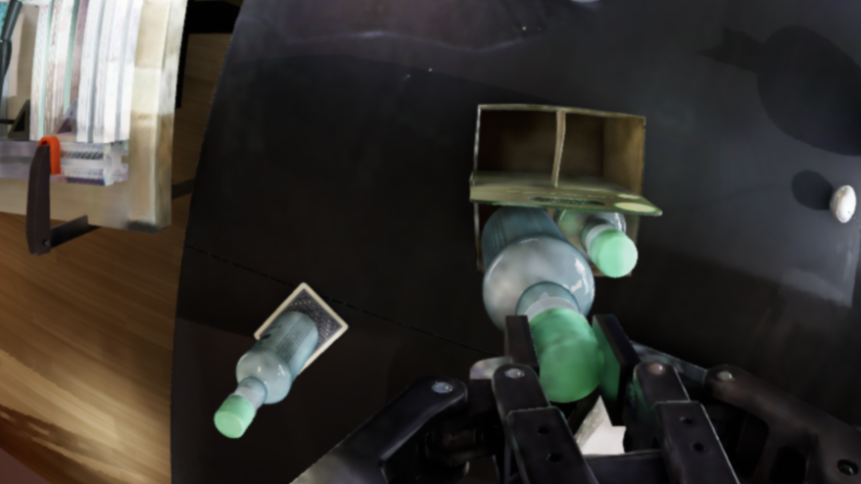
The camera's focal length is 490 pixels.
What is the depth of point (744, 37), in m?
0.373
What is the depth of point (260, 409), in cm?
50.6
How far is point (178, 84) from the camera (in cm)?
91.9
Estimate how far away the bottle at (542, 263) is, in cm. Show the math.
Physical size ≈ 4.4 cm
Edge pixels: (484, 272), (584, 258)
Apparent size = √((584 − 484)² + (272 − 258)²) = 101 px
Distance = focal length × physical size / apparent size = 490 × 4.4 / 101 = 21.3 cm
